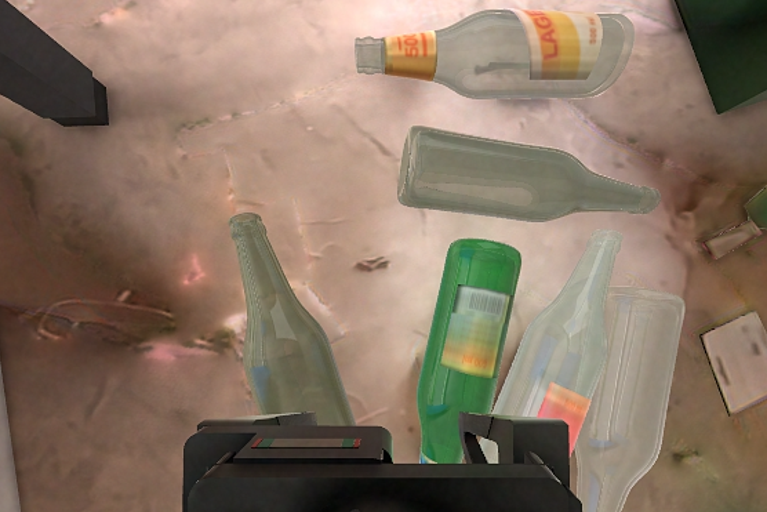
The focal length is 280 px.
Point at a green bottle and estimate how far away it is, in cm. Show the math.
Location: (482, 338)
Endpoints: (426, 345), (502, 361)
Size in pixels = sqrt((502 - 426)^2 + (361 - 345)^2) = 78 px
True size: about 6.7 cm
Depth = focal length * true size / size in pixels = 280 * 6.7 / 78 = 24.1 cm
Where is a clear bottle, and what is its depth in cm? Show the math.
Location: (574, 42)
Endpoints: (354, 53), (631, 53)
Size in pixels = 631 - 354 = 277 px
True size: about 27.2 cm
Depth = focal length * true size / size in pixels = 280 * 27.2 / 277 = 27.5 cm
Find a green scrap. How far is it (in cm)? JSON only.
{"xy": [763, 206], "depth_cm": 34.6}
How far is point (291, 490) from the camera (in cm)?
7.5
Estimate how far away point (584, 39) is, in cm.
26.4
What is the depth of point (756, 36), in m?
0.311
